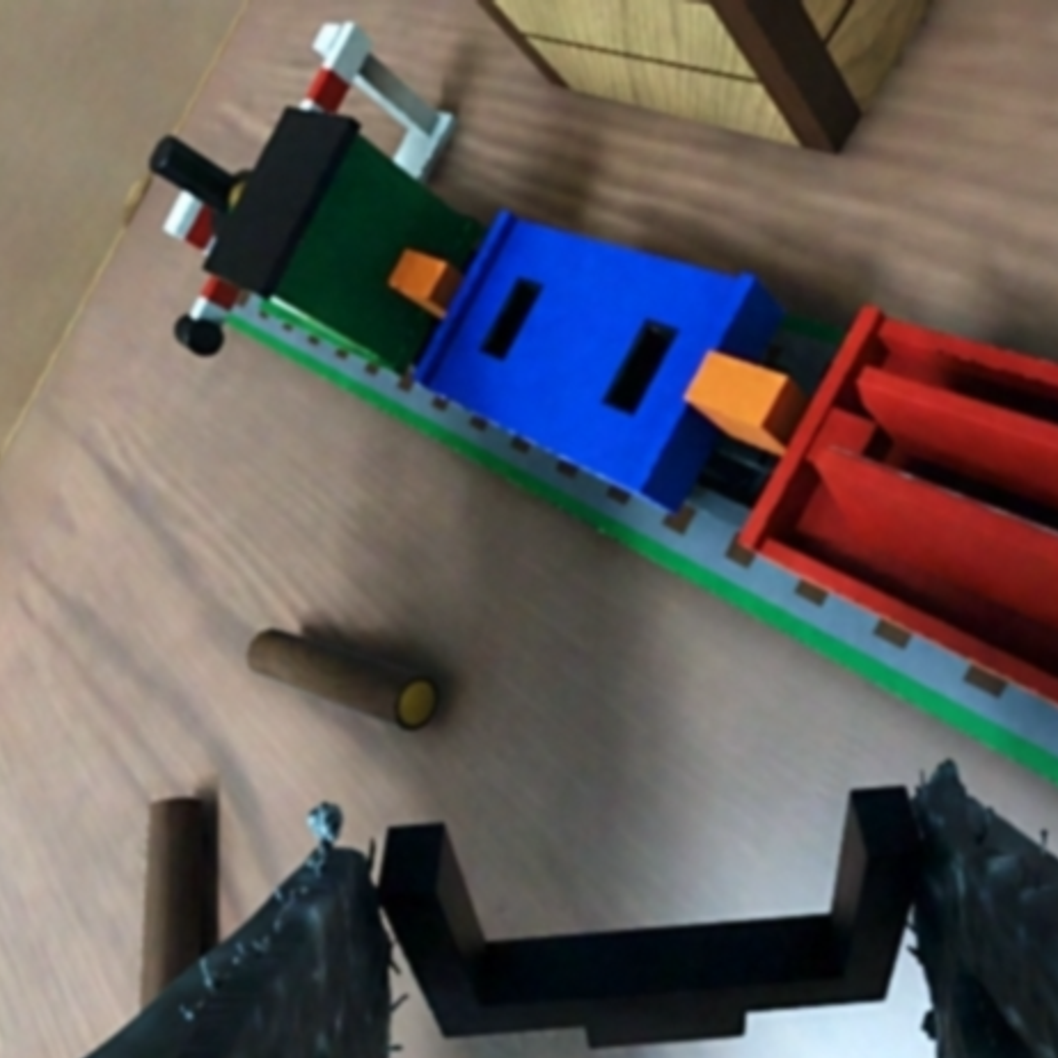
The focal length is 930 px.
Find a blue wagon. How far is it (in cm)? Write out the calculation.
Pixel: (559, 351)
Endpoints: (572, 463), (673, 261)
Apparent span = √((673 − 572)² + (463 − 261)²) = 226 px
True span ≈ 5.6 cm
Depth = focal length × true span / apparent span = 930 × 5.6 / 226 = 23.0 cm
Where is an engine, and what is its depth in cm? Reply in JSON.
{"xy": [344, 193], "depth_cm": 26.4}
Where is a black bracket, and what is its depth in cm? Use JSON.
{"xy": [665, 997], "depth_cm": 10.8}
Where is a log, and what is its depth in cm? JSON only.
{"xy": [168, 960], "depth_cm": 31.6}
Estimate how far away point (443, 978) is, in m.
0.101
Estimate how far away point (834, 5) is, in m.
0.247
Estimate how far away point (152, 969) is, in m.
0.314
